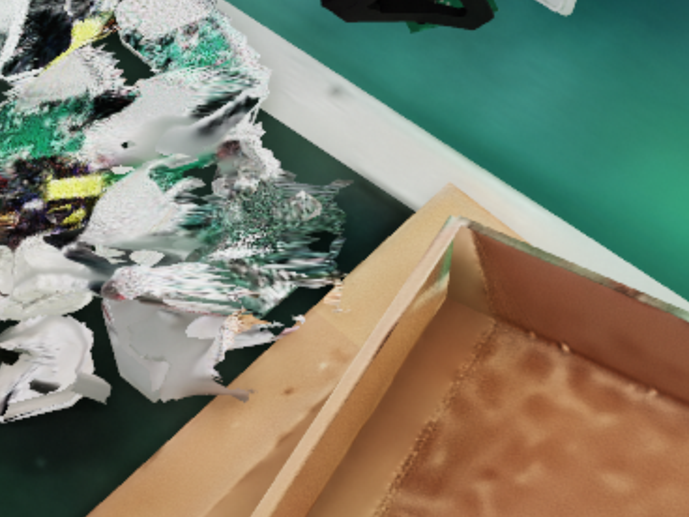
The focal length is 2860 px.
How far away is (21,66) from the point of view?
1434 mm

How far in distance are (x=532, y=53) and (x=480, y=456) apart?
0.795 ft

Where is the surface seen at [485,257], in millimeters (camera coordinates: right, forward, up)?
(65, 1314, 0)

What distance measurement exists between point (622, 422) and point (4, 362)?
0.941ft

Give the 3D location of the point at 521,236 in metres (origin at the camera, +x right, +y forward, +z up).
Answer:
(0.085, 1.379, 0.010)

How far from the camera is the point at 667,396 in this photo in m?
1.321

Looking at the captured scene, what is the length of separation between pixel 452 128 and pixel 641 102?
3.77 inches

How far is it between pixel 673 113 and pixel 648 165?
0.035 m

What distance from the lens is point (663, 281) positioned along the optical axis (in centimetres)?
136.6

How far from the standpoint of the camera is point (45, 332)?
1.327m

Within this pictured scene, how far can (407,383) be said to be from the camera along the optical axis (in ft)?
4.365

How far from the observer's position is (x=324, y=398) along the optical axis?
1.329 metres

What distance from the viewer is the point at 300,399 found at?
4.361ft

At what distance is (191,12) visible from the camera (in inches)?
57.07

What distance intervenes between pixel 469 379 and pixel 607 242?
4.18 inches

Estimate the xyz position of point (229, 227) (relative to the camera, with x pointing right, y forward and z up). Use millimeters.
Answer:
(-55, 1368, 15)

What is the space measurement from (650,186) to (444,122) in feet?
0.354

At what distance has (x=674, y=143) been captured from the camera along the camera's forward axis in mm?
1413
